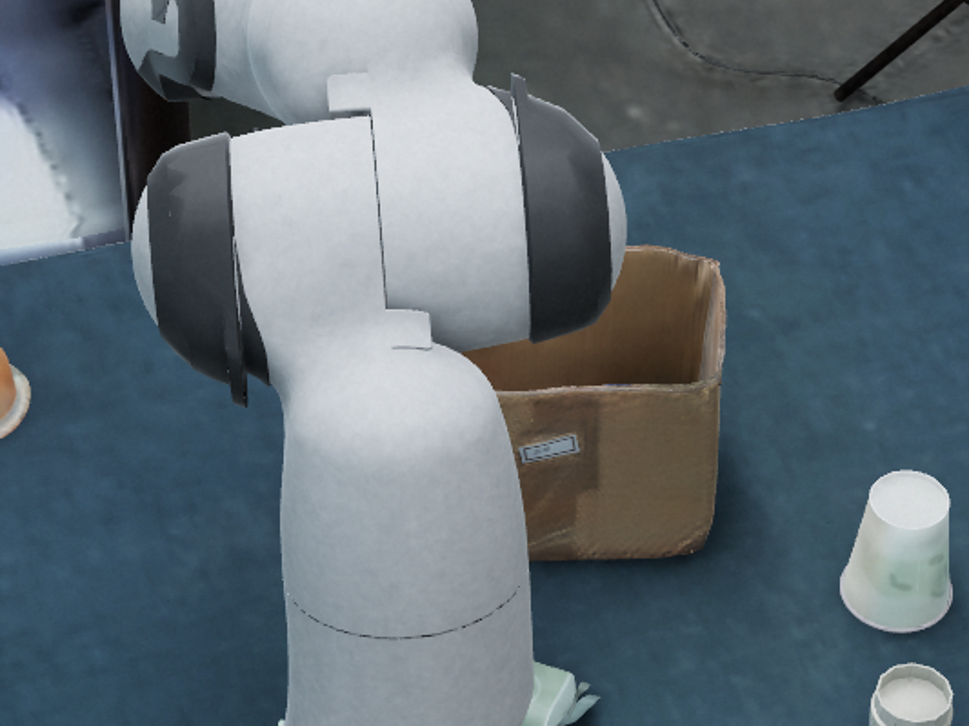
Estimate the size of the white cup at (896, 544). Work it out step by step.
Physical size: about 10.5 cm
Edge pixels: (896, 471), (896, 630)
Size in pixels = 630 - 471 = 159 px
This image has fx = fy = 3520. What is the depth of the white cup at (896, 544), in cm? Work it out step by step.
Distance from the camera = focal length * physical size / size in pixels = 3520 * 10.5 / 159 = 232.5 cm
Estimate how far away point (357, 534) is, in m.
1.511
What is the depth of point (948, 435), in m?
2.410
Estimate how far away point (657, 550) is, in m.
2.308
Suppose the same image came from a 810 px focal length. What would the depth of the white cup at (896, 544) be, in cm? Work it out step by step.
Distance from the camera = focal length * physical size / size in pixels = 810 * 10.5 / 159 = 53.5 cm
